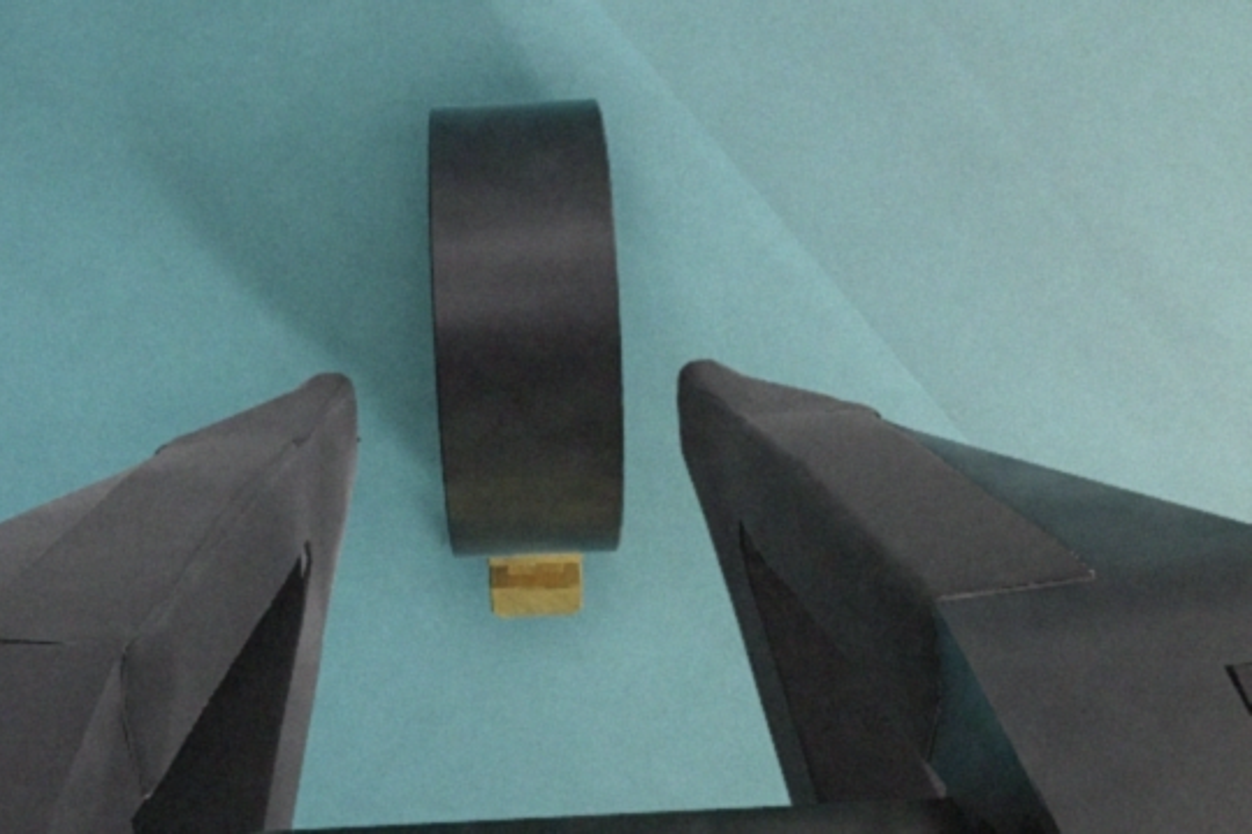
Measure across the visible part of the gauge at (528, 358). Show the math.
Physical size ~ 1.8 cm
Opposite edges: (435, 363), (621, 354)
Size in pixels = sqrt((621 - 435)**2 + (363 - 354)**2) = 186 px
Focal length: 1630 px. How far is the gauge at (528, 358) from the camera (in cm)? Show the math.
Distance = focal length * physical size / size in pixels = 1630 * 1.8 / 186 = 15.8 cm
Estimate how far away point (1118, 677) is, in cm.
8.4
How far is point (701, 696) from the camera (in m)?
0.235
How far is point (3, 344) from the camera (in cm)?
20.9
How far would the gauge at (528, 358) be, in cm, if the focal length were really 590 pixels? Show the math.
Distance = focal length * physical size / size in pixels = 590 * 1.8 / 186 = 5.7 cm
